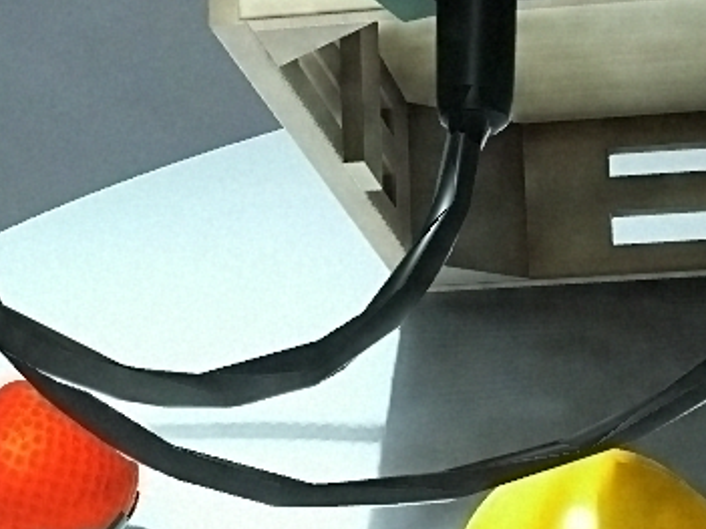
So how far away from us is the spot at x=53, y=258 in this picture? Answer in centimeters. Format: JSON
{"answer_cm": 108.8}
Is the spot at x=431, y=373 more than 140 centimetres from where the picture was taken? Format: JSON
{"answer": false}
Tell me which of the spot at x=670, y=417 and the spot at x=328, y=182 is more distant from the lens. Format: JSON
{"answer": "spot at x=328, y=182"}
How far is the spot at x=670, y=417 to the spot at x=328, y=182? Answer in centimeters. Format: JSON
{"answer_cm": 30.3}
Quick one: depth of the spot at x=596, y=294? Answer in centimeters. Format: JSON
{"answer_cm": 97.6}
From this vantage point, how far off is the spot at x=328, y=451? Answer in centimeters. Format: JSON
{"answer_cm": 85.5}
